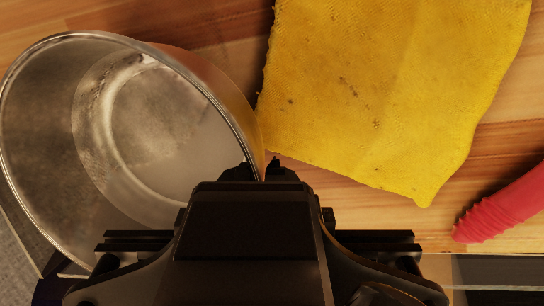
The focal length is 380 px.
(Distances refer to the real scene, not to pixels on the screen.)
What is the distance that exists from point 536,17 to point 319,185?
0.125 m

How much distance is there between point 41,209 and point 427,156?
0.183m

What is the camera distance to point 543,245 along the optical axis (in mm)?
198

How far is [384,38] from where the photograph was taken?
0.162 metres

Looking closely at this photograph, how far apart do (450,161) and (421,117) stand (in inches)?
0.96

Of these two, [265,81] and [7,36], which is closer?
[265,81]

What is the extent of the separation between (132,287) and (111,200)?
119mm

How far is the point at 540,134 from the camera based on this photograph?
0.174 metres

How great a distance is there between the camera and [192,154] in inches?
7.62

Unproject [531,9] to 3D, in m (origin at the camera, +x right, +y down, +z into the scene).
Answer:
(0.105, -0.058, 0.154)

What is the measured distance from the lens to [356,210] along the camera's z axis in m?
0.217

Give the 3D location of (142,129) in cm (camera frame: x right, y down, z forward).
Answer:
(-6.7, -1.2, 19.5)

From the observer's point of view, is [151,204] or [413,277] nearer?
[413,277]

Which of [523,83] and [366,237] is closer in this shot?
[366,237]

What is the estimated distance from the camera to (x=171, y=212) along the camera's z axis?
0.209 m

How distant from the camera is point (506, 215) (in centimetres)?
18.0

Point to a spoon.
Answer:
(531, 190)

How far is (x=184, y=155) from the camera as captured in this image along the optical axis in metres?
0.195
